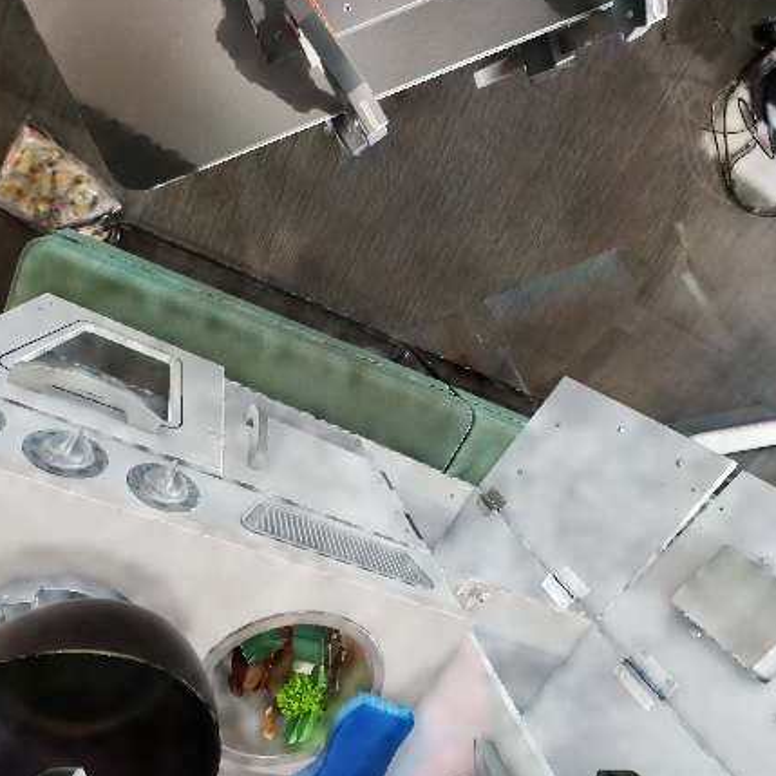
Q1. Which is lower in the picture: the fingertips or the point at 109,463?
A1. the fingertips

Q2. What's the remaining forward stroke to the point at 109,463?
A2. approx. 9.6 in

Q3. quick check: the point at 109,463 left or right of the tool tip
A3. left

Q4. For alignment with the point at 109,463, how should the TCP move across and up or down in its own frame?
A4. 6.7 in to the left, 4.3 in down

